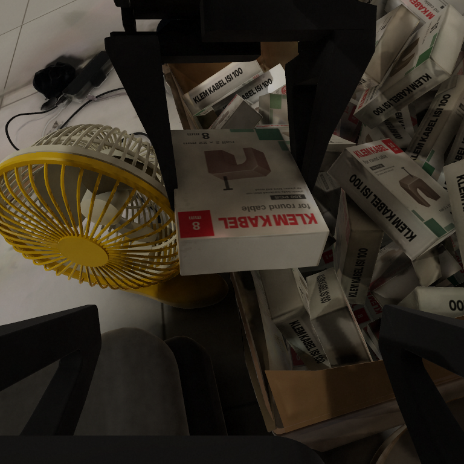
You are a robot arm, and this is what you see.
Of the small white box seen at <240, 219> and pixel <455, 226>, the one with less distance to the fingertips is the small white box seen at <240, 219>.
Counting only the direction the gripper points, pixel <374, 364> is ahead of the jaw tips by 8.3 centimetres.
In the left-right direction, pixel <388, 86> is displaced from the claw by 13.1 centimetres right.
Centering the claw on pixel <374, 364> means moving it 7.7 centimetres right and 7.6 centimetres down.
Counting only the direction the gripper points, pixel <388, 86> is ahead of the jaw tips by 25.4 centimetres.
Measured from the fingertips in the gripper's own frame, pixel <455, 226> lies 15.2 centimetres right, 1.9 centimetres down and 15.8 centimetres forward.
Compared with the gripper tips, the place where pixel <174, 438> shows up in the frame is lower.
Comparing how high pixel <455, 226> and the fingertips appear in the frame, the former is higher.
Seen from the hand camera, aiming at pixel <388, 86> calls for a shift up.
